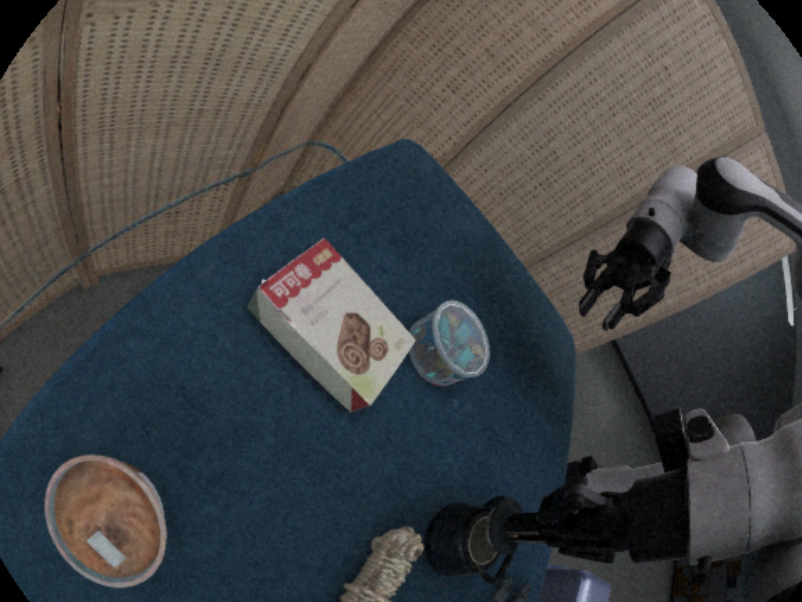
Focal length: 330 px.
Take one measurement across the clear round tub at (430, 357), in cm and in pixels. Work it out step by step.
Real size ~ 9.1 cm
Edge pixels: (417, 322), (446, 385)
Size in the image = sqrt((446 - 417)**2 + (385 - 322)**2) = 69 px
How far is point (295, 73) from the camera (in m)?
0.48
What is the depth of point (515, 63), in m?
0.68
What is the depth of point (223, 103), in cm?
46.6
